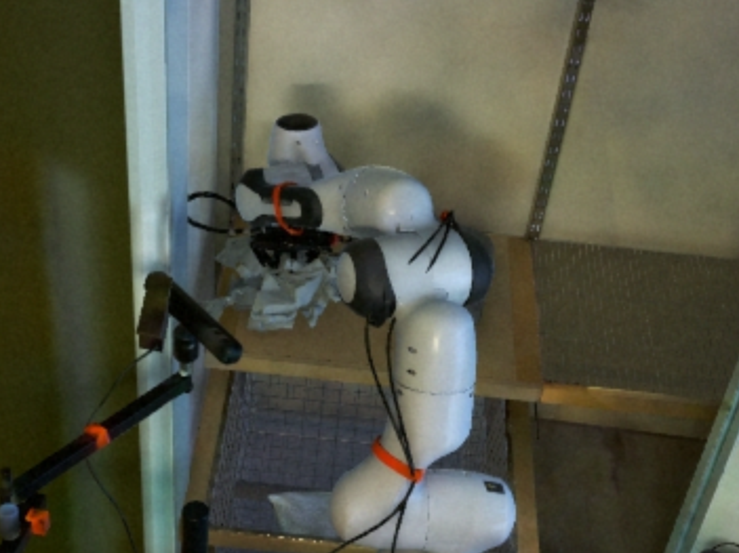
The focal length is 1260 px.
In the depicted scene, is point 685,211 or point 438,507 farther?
point 685,211

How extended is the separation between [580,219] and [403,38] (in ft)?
1.79

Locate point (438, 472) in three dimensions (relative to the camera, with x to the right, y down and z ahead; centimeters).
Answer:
(9.5, 26.8, 173.1)

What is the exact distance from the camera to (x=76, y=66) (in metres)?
1.52

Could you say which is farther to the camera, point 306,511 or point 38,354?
point 306,511

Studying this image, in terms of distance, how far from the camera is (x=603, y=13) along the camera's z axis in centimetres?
228.0

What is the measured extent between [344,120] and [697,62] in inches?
26.23

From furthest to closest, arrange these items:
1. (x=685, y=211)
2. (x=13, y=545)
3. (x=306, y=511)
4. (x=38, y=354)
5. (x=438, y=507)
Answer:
(x=685, y=211) > (x=306, y=511) > (x=38, y=354) > (x=438, y=507) > (x=13, y=545)

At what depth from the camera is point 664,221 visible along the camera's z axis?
2.56m

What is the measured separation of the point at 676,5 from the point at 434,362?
98.7 centimetres

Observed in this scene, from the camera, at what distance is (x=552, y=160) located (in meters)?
2.45

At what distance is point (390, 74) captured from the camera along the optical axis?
2.38m

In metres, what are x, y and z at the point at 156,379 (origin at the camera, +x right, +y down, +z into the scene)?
(-0.313, 0.152, 1.839)

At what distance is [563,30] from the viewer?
230.5 centimetres

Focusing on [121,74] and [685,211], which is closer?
[121,74]

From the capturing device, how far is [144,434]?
75.22 inches

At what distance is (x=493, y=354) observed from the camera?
229.2 centimetres

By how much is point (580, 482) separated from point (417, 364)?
125.2 centimetres

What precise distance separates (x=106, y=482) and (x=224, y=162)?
2.538 ft

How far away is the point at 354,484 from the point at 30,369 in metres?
0.53

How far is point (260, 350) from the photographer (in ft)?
7.35

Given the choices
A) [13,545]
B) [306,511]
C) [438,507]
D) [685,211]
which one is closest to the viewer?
[13,545]

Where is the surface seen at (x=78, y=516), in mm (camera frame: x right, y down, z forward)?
(-482, 399, 2071)
